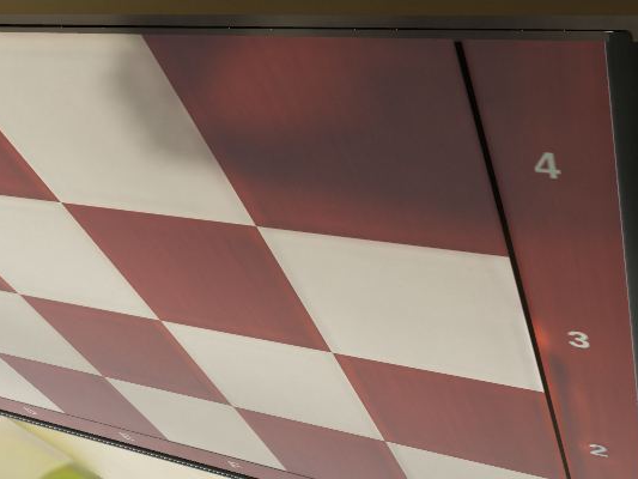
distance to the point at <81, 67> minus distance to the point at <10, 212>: -4.2 cm
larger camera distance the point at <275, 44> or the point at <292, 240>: the point at <292, 240>
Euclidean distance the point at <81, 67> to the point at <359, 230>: 3.9 cm
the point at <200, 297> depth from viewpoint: 15.0 cm
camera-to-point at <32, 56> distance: 10.8 cm
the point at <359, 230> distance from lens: 11.5 cm
